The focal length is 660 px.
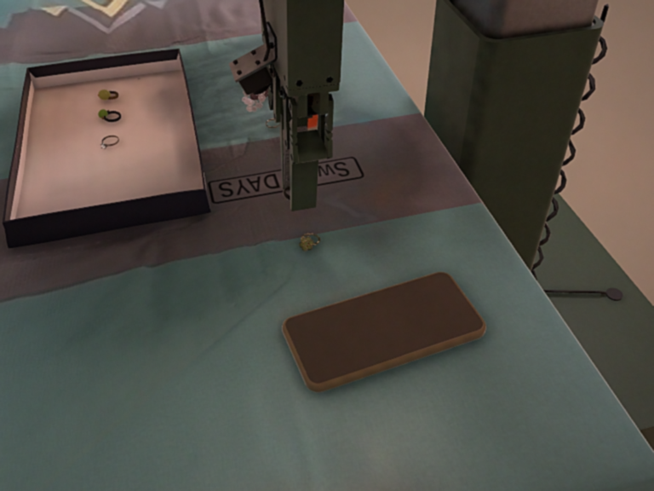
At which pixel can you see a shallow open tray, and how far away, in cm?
(157, 160), 73.1 cm

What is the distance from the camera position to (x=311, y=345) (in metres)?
0.531

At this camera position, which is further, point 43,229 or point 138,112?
point 138,112

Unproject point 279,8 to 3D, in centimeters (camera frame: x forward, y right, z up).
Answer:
(45.6, -3.3, 16.5)

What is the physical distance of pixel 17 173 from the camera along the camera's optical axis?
69.1 cm

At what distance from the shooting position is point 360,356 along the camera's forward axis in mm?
523

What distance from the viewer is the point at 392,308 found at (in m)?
0.559

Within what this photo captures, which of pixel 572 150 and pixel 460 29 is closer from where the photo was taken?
pixel 460 29

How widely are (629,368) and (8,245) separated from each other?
2.973 ft

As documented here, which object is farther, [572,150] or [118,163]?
[572,150]

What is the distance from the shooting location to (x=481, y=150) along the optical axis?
0.777 m

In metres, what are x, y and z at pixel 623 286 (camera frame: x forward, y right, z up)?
(1.166, 0.527, -0.073)

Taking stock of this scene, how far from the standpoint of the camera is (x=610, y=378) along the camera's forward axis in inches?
40.40

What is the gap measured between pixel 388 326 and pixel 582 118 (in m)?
0.501

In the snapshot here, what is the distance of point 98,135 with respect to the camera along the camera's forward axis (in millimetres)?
769

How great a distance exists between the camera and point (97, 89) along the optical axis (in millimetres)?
845

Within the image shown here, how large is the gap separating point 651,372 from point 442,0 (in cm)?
67.0

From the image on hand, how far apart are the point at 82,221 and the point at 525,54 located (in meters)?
0.489
